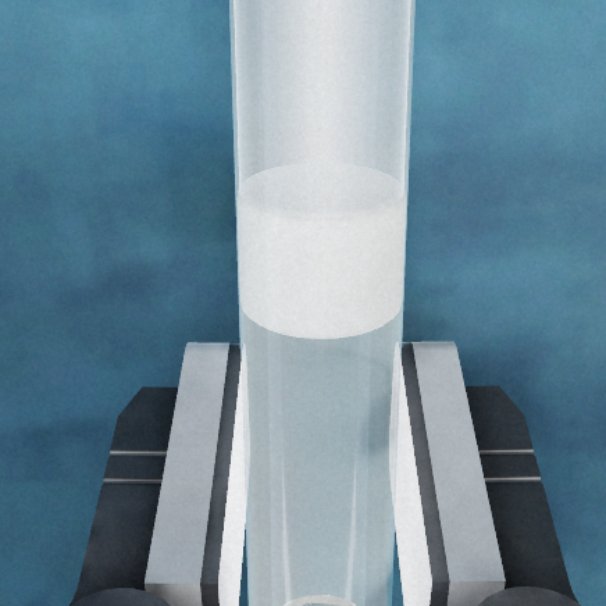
Prompt: Are the camera and the surface at (161, 267) separated by more than 70 millimeters? (yes/no)
Response: yes

Prompt: From the viewpoint of this shot, is the surface at (196, 39) under 200 millimeters away? (yes/no)
Response: yes

Prompt: Could you estimate how far the surface at (39, 509) is from the camera?
Response: 168 millimeters

Prompt: I'm wondering how far the surface at (161, 267) is from the surface at (39, 509).
Response: 48 millimeters

Prompt: From this vantage point, how far off is the surface at (467, 335)?
Response: 153 millimeters

Prompt: Does the surface at (435, 310) lie beyond 90 millimeters of the camera? (yes/no)
Response: yes

Prompt: What is the depth value of the surface at (74, 416)?
Response: 160 millimeters

